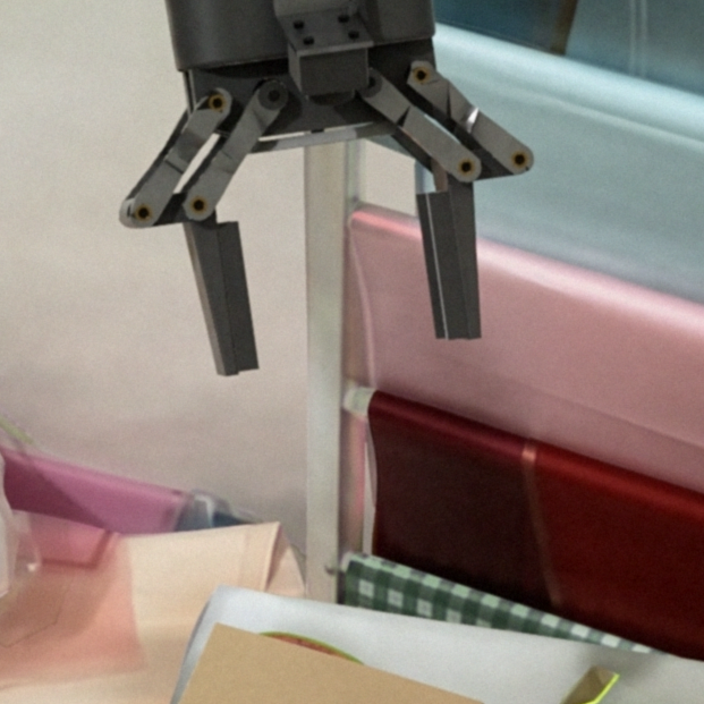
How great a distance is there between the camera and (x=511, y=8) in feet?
5.775

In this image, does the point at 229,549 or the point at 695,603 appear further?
the point at 229,549

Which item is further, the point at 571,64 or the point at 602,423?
the point at 602,423

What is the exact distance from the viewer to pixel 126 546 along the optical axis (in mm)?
2225

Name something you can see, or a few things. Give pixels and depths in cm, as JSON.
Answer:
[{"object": "white rack", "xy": [324, 277], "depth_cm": 191.4}]

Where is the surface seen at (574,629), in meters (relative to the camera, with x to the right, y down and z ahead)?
(0.131, 0.164, 2.029)

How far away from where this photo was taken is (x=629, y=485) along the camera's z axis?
1.928 m

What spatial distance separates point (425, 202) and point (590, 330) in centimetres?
62.3

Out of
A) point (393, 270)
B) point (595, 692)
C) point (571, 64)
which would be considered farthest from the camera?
point (393, 270)

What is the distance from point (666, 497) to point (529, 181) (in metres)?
0.217

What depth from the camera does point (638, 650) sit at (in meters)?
2.016

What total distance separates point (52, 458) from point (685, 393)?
2.196ft

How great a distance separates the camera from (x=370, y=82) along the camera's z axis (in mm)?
1218

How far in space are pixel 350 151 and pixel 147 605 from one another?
42.4 cm

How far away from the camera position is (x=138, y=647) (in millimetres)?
2109

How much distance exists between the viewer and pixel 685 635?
78.82 inches

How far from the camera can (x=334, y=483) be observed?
6.642 feet

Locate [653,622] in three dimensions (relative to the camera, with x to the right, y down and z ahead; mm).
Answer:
(176, 158, 2007)
